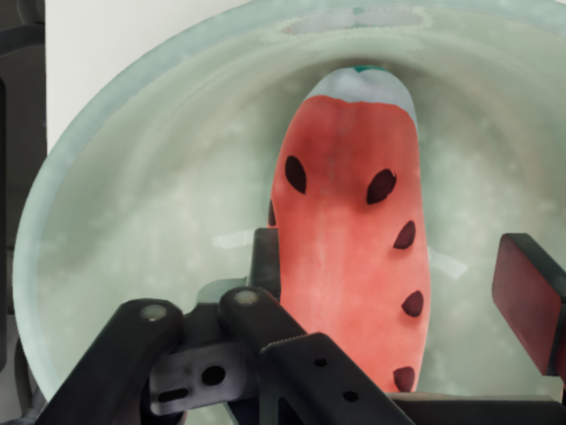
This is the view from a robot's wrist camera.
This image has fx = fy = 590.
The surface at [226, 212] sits twenty centimetres from the camera.
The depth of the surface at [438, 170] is twenty centimetres.
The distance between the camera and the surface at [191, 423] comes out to eighteen centimetres.
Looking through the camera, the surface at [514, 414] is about ten centimetres away.
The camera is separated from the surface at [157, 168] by seventeen centimetres.
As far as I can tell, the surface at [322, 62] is seventeen centimetres from the camera.
